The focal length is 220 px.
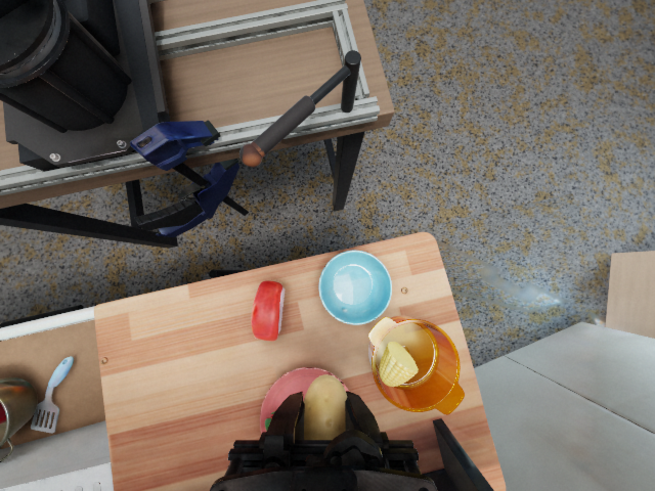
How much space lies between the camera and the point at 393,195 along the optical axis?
2.652ft

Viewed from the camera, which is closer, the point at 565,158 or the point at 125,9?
the point at 125,9

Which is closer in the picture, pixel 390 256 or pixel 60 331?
pixel 390 256

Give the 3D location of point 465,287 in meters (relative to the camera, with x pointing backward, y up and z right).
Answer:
(-0.774, -0.146, 0.474)

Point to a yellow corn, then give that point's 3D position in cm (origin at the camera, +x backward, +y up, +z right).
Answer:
[395, 356], at (-21.2, -10.5, 6.4)

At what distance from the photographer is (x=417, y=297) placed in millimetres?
249

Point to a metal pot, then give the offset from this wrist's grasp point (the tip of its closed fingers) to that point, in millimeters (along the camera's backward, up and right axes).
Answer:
(24, 393), offset (-138, -79, -402)

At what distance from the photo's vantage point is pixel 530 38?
880 millimetres

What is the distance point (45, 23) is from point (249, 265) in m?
0.662

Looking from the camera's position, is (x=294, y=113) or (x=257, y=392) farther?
(x=257, y=392)

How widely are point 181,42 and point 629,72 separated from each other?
5.012 feet

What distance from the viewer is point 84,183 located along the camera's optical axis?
0.270 meters

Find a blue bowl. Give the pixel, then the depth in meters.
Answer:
(366, 296), 0.245 meters

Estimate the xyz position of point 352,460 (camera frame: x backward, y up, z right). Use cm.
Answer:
(-10.6, -10.2, 1.2)

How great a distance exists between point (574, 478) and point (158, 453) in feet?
2.093

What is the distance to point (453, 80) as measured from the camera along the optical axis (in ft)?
2.818

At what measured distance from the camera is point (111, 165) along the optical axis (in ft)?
0.798

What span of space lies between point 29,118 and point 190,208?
0.161 meters

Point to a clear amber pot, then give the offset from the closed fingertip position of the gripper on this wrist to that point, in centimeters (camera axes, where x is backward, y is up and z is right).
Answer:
(439, 353), offset (-7.5, 0.4, 11.9)

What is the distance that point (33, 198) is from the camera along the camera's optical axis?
27.7 centimetres

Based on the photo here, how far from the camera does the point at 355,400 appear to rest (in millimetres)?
151
